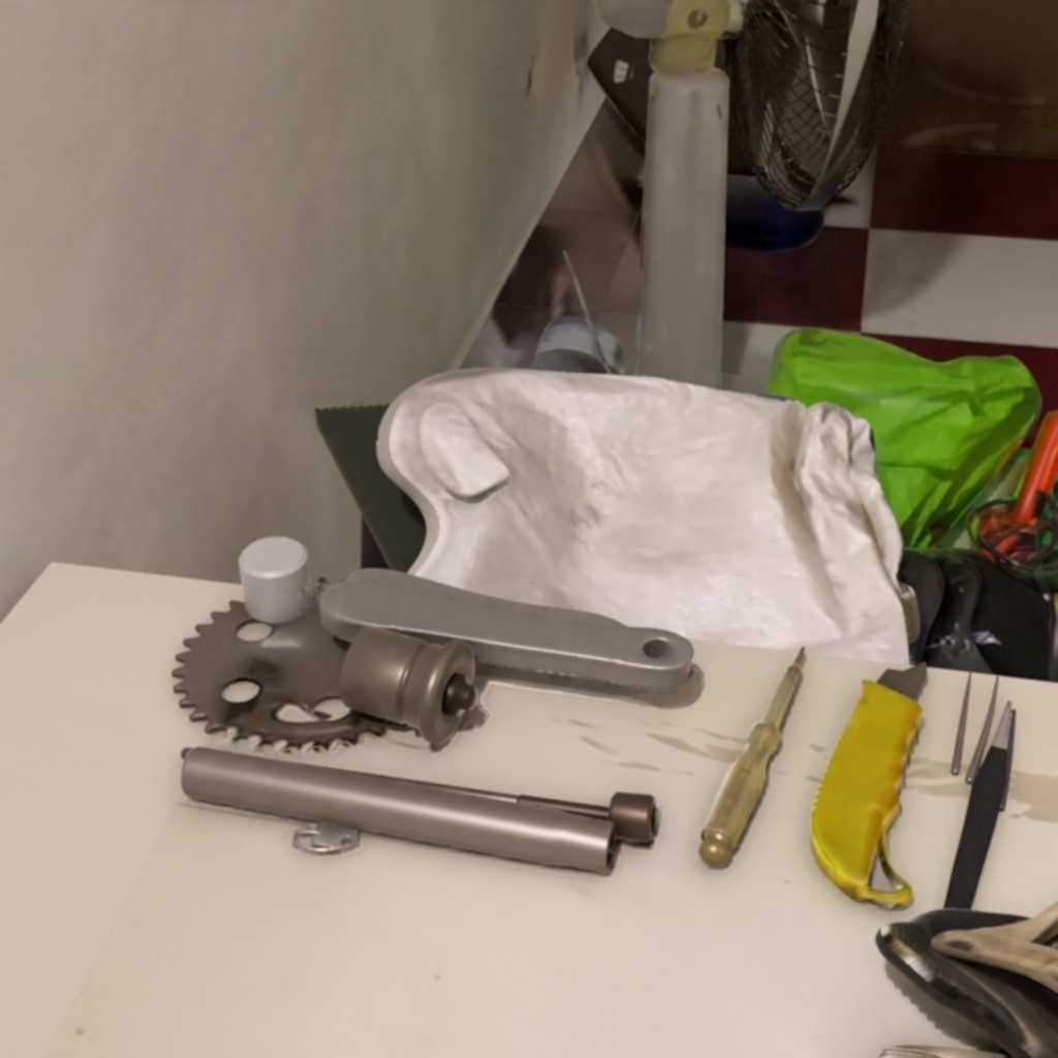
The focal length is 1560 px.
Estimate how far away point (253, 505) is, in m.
1.164
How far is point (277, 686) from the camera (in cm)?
73.3
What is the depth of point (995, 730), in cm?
70.4
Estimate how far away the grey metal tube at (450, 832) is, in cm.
66.6
